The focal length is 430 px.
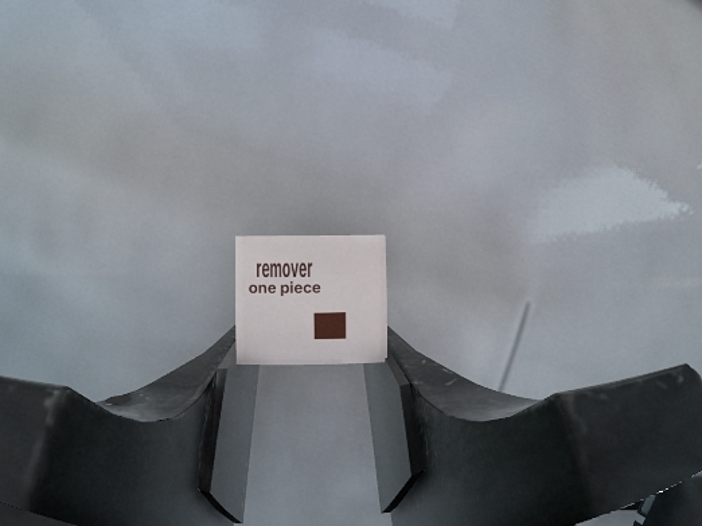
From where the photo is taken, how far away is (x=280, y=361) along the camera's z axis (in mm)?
101

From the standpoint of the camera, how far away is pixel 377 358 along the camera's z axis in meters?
0.10

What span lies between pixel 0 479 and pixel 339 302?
3.30 inches

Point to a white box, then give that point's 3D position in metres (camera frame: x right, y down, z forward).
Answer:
[324, 291], at (-0.006, 0.007, 0.103)

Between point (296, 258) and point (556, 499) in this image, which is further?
point (296, 258)

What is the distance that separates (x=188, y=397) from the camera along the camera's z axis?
76mm

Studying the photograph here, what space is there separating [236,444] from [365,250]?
5.8cm

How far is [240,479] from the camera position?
4.12 inches

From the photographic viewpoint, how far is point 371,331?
10.4 cm

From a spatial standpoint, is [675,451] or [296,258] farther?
[296,258]

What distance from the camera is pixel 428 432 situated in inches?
2.99

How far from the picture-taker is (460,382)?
0.09 m

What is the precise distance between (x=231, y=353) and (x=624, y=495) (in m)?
0.09

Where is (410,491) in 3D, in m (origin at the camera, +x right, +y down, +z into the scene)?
(0.015, 0.052, 0.089)

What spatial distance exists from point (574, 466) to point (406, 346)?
0.08 metres

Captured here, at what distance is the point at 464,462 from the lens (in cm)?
5.8

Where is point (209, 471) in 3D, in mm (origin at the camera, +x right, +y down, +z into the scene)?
(-26, 42, 75)

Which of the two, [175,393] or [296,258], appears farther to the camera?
[296,258]
